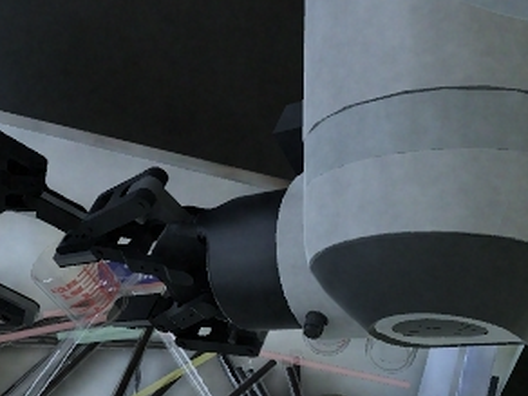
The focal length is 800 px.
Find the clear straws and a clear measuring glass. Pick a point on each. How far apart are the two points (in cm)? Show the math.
Clear straws: at (169, 337), depth ~ 64.4 cm
Clear measuring glass: at (98, 304), depth ~ 50.8 cm
Difference across the image ~ 4.5 cm
Depth difference = 64.4 - 50.8 = 13.6 cm
Distance = sqrt(difference across the image**2 + depth difference**2) = sqrt(4.5**2 + 13.6**2) = 14.3 cm
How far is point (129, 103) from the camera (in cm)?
57.8
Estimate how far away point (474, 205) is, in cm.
23.7
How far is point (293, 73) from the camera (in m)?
0.504
